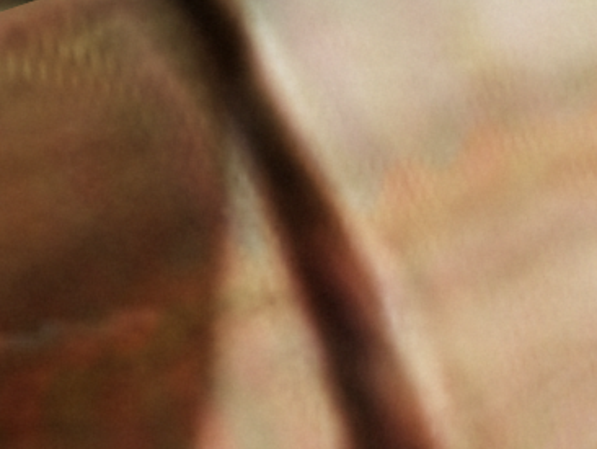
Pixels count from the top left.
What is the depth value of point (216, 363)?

Looks like 85 millimeters.

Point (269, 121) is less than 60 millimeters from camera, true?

no

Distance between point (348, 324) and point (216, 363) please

My estimate is 11 millimeters.

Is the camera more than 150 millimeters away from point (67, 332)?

no

